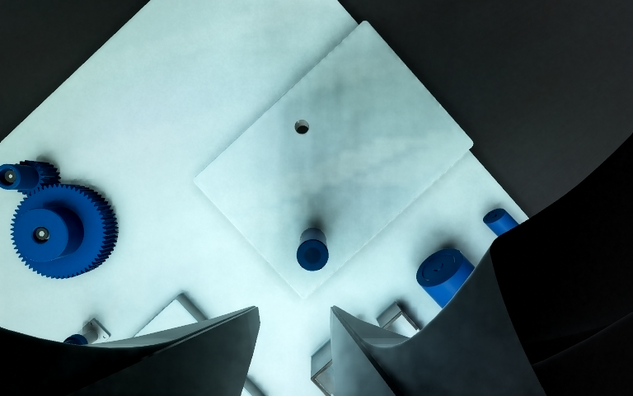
What's the distance from my viewpoint to the blue upright peg at (310, 254)? Don't use digits. Answer: One hundred eighteen millimetres
What's the distance from my viewpoint to the small blue gear at (35, 172)? Don't use digits. Answer: One hundred fifty-three millimetres
What's the distance from my viewpoint to the large blue gear at (72, 214)? Don't use digits. Answer: One hundred fifty-three millimetres
What's the distance from my viewpoint to the surface at (26, 152)? Don't use digits. Answer: One hundred sixty-four millimetres
What's the distance from my viewpoint to the surface at (432, 105)? Don't use digits. Answer: One hundred fifty-one millimetres
What's the distance from my viewpoint to the surface at (211, 73)? Don't use digits. Answer: One hundred sixty-three millimetres
Along the viewing direction, how far away is the surface at (315, 107)? Don't use digits. Answer: One hundred fifty-one millimetres
Can you tell if the surface at (514, 159) is more than 130 millimetres away from the camera? Reply YES or NO. Answer: YES
